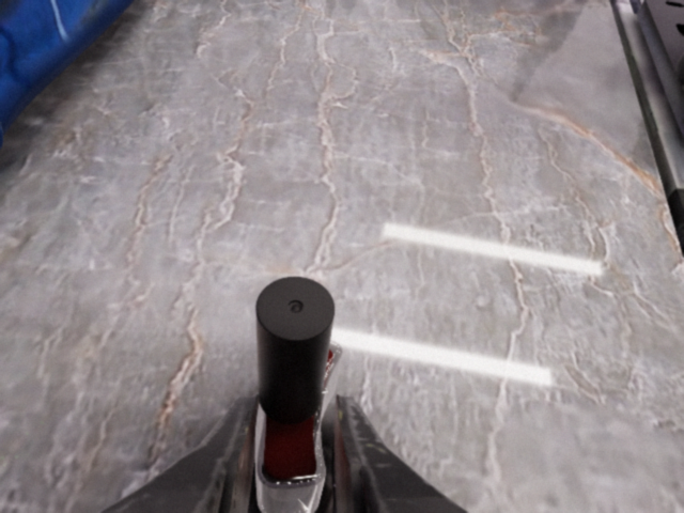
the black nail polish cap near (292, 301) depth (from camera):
103 millimeters.
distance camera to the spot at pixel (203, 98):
247 millimeters.
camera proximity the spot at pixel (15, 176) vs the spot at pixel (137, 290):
The spot at pixel (137, 290).
